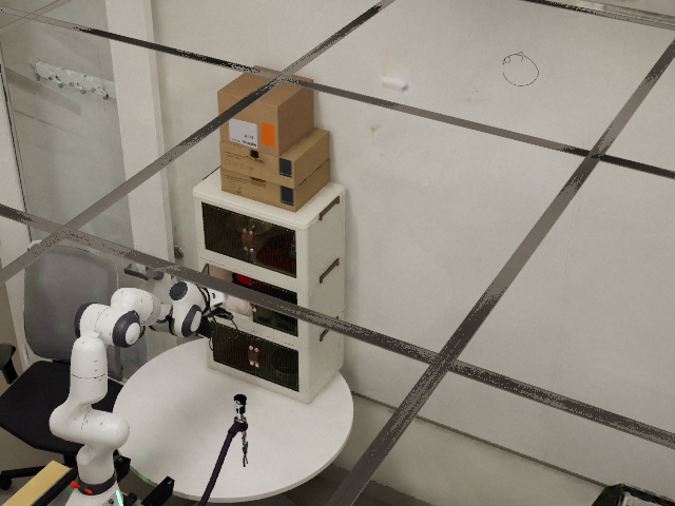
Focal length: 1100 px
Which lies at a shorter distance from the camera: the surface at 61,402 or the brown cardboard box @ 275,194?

The brown cardboard box @ 275,194.

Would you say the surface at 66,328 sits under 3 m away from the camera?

No.

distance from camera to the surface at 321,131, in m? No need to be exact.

Roughly 3.9 m.

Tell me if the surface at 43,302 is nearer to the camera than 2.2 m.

No.

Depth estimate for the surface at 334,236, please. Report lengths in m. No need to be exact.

Roughly 4.0 m.

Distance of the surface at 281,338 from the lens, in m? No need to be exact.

Roughly 4.1 m.

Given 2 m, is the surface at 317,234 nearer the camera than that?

No.

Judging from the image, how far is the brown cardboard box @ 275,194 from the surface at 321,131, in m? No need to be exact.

Roughly 0.3 m.

